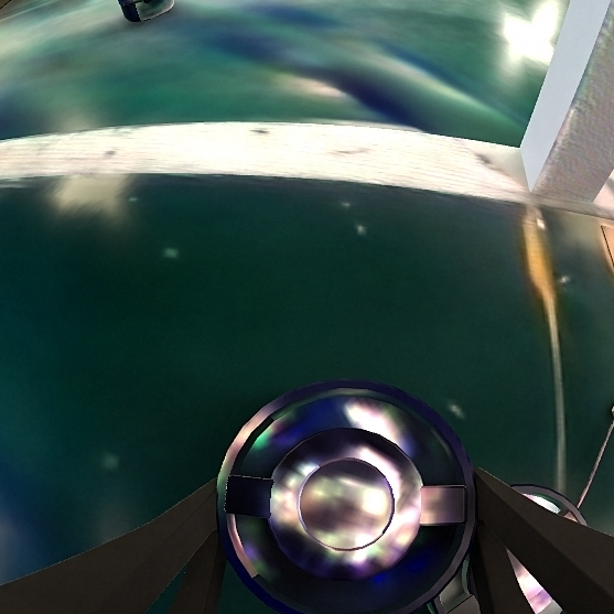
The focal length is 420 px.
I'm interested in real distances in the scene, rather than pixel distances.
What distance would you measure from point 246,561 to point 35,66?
0.532 metres

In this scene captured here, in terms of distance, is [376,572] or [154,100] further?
[154,100]

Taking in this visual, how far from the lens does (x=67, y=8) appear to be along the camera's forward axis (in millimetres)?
469

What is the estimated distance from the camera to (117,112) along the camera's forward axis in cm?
28.3

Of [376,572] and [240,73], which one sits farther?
[240,73]

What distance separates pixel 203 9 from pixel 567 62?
388 mm

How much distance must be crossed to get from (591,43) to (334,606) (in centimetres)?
22.3

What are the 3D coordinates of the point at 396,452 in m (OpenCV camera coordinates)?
(0.021, 0.036, 0.097)

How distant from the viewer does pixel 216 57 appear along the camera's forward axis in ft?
1.011

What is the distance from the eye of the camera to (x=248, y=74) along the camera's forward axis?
289 mm

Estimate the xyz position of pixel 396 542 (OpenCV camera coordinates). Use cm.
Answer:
(2.0, 5.5, 8.6)

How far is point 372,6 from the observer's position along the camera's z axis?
1.132 feet

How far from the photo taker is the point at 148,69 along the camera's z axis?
0.312 meters

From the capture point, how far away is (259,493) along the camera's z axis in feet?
0.312

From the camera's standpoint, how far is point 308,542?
8.8cm

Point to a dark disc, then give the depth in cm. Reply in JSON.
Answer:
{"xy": [324, 517], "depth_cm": 8.8}

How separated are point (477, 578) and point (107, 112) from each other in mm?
361

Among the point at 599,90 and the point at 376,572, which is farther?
the point at 599,90
